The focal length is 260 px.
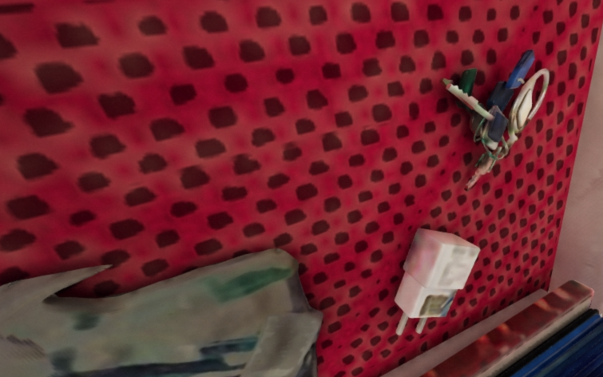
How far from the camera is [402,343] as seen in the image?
171 millimetres

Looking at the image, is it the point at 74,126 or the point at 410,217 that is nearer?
the point at 74,126

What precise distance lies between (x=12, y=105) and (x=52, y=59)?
1.8 centimetres

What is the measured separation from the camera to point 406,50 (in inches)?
4.67

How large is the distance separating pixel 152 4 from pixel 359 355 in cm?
20.3

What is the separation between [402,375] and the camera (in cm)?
16.7

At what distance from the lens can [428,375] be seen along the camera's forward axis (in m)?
0.15

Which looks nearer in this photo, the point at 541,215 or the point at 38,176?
the point at 38,176

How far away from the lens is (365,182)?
0.13 meters

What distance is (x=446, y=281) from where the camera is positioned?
131 millimetres

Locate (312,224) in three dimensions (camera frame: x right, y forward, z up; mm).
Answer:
(8, 129, -19)

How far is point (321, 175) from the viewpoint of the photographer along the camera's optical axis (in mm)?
124

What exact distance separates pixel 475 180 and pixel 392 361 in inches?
5.66

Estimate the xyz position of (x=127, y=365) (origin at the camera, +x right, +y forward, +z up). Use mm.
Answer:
(-71, 119, -77)

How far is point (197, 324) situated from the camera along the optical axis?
0.12m

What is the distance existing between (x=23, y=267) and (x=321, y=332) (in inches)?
5.13

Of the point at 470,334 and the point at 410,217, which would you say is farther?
the point at 470,334

